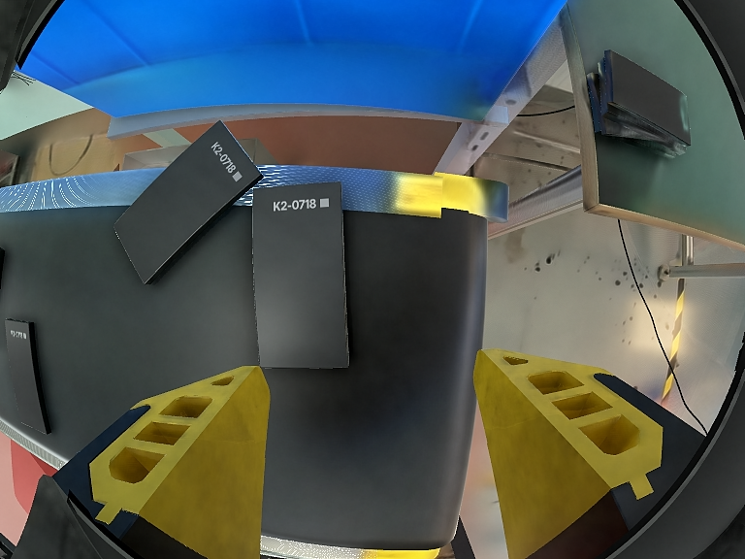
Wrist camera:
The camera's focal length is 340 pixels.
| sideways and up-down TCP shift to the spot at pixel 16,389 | Left 28.8 centimetres; down 8.3 centimetres |
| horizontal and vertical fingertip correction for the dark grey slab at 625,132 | Right 18.3 centimetres; up 7.1 centimetres |
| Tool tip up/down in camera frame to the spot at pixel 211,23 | Up |
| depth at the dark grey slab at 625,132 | 17.5 centimetres |
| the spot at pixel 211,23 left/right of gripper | Left |
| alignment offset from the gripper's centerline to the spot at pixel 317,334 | Left 2.3 centimetres; down 2.9 centimetres |
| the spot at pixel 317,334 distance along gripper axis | 5.3 centimetres |
